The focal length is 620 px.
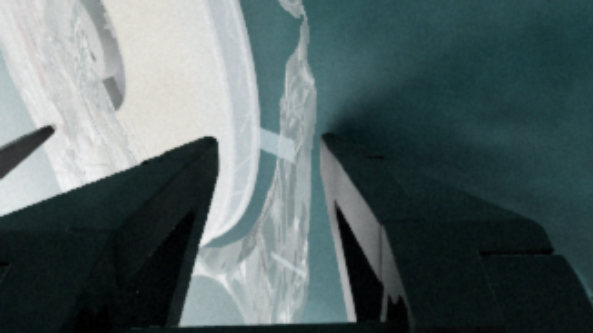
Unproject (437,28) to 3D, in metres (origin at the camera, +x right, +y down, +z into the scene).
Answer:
(0.028, -0.028, 0.125)

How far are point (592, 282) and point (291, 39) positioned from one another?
0.09 metres

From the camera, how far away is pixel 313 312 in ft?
0.69

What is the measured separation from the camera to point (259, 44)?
17.1 centimetres

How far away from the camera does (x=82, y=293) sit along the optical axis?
8.3 cm

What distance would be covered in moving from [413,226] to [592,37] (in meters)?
0.04

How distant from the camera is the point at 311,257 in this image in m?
0.20

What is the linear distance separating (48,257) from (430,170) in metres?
0.09

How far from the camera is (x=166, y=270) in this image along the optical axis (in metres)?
0.14

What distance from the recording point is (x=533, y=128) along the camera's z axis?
0.12 m

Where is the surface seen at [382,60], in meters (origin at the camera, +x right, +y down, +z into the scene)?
(0.019, -0.024, 0.140)

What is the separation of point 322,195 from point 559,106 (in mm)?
80

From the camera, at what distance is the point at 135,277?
0.14 metres

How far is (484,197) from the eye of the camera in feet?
0.44

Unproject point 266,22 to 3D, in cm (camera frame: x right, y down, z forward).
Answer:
(-0.8, -3.8, 16.5)

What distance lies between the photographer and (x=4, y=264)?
8.8cm
